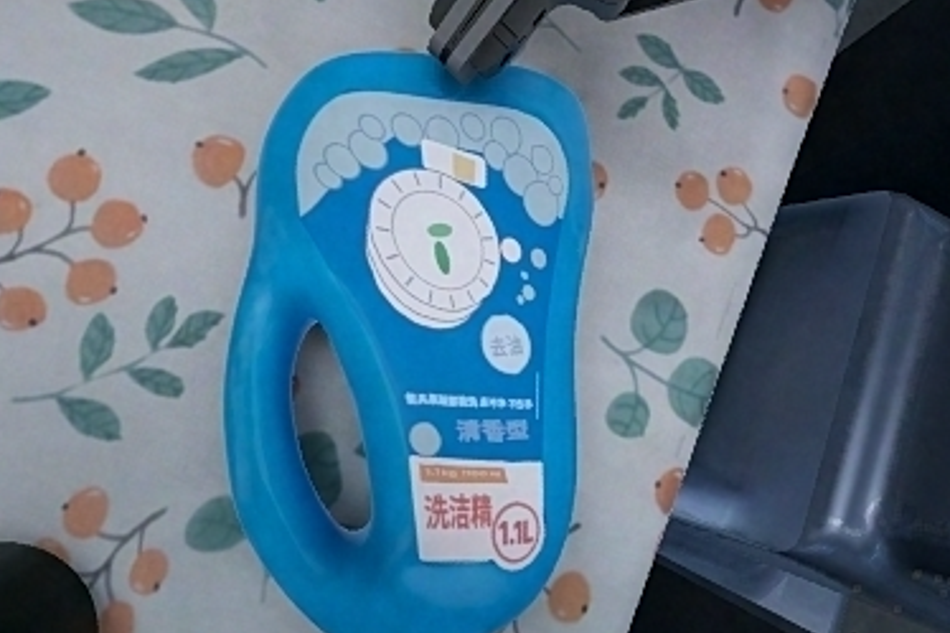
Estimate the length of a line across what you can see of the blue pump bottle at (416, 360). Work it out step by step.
Real size ≈ 12.6 cm
Opposite edges: (228, 348), (573, 370)
Size in pixels = √((573 - 228)² + (370 - 348)²) = 346 px
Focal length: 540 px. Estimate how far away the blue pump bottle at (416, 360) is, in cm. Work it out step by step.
Depth = focal length · real size / size in pixels = 540 · 12.6 / 346 = 19.7 cm
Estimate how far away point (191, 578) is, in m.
0.225
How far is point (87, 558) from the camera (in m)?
0.221
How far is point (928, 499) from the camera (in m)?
0.305
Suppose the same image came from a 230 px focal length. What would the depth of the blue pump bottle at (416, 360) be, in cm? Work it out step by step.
Depth = focal length · real size / size in pixels = 230 · 12.6 / 346 = 8.4 cm
